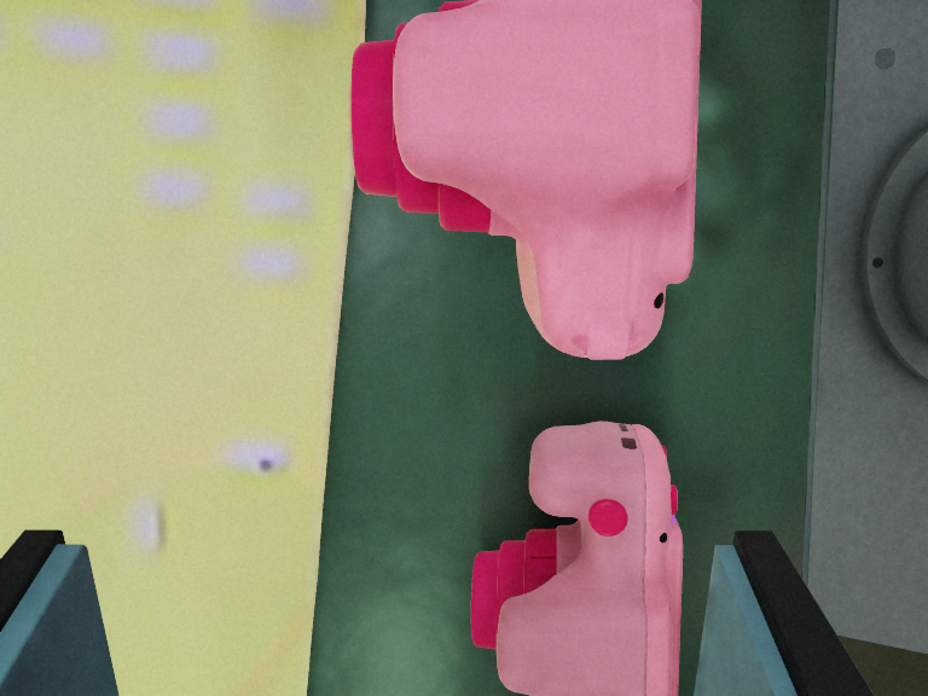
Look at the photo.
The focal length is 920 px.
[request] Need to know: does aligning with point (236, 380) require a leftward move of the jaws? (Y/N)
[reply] Y.
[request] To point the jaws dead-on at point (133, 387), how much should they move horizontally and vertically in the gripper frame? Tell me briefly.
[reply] It's 79 millimetres to the left and 35 millimetres down.
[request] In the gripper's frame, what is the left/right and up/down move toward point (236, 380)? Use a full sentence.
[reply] The gripper should go 52 millimetres to the left and 34 millimetres down.
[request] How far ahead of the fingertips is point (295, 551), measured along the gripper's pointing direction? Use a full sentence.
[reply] Moving straight along its axis, the tool tip reaches the level of point (295, 551) after 118 millimetres.
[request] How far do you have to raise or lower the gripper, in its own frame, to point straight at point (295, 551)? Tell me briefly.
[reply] Go 79 millimetres down.
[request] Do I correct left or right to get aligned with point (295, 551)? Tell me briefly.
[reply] To reach point (295, 551), the hand has to go left.
